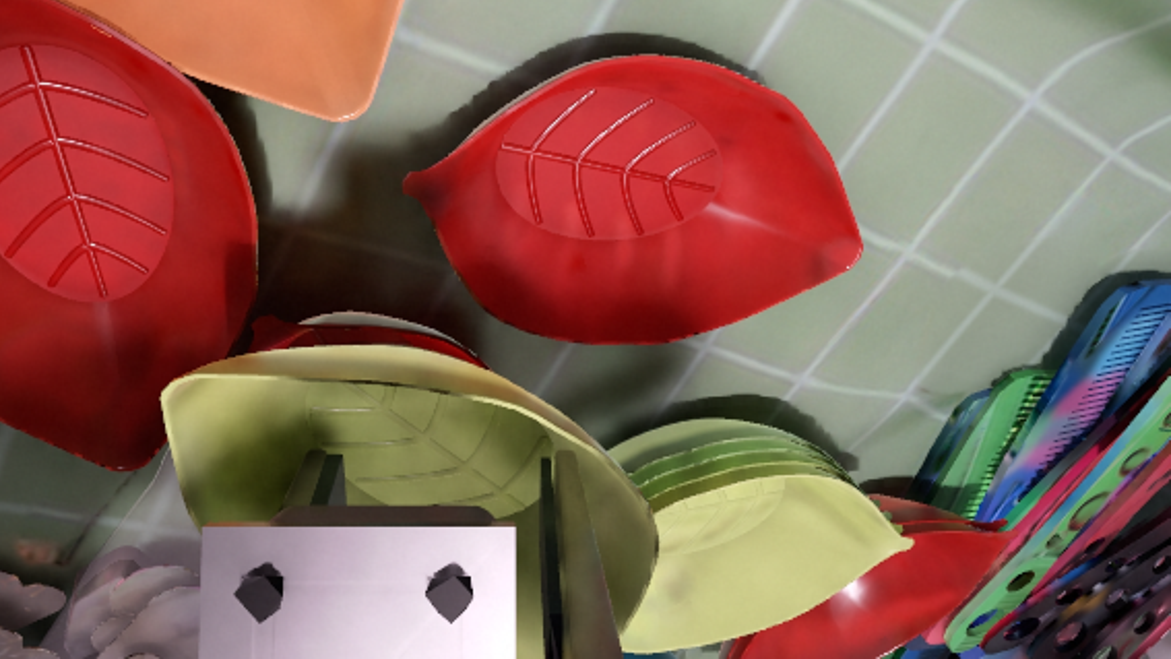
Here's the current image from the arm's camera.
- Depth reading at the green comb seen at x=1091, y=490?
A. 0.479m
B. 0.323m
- B.
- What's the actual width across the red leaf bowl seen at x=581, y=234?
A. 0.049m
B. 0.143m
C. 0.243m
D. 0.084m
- D.
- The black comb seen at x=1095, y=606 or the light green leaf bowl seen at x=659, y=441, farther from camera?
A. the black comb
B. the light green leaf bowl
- A.
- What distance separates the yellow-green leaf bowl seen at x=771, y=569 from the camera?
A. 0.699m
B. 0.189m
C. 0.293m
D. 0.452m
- C.
